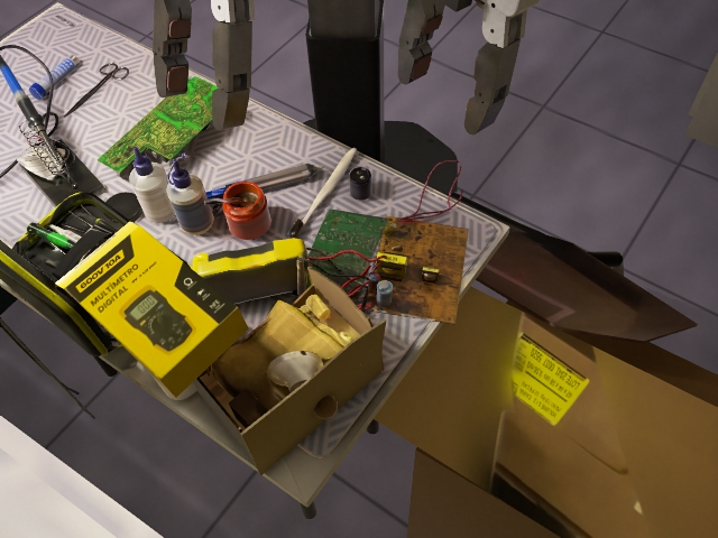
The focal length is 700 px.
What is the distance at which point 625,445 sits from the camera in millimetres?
961

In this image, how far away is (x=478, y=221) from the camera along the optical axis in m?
1.046

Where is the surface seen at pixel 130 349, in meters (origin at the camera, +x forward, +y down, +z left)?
(0.739, 0.084, 0.240)

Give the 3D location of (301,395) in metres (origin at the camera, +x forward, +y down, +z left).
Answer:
(0.786, 0.141, 0.065)

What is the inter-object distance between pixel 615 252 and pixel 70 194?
3.190ft

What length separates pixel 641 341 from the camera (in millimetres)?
1050

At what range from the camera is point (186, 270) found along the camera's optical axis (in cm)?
78.4

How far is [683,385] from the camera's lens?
3.669 feet

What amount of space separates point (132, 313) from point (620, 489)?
0.676 meters

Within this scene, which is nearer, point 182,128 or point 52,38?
point 182,128

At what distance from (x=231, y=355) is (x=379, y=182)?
0.391 metres

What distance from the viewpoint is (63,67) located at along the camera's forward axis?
1.242 m

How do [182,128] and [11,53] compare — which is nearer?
[182,128]

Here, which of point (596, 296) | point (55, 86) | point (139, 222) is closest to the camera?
point (139, 222)

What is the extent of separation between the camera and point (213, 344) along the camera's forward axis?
2.506ft

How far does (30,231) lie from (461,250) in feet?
2.052

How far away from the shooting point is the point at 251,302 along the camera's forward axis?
979 millimetres
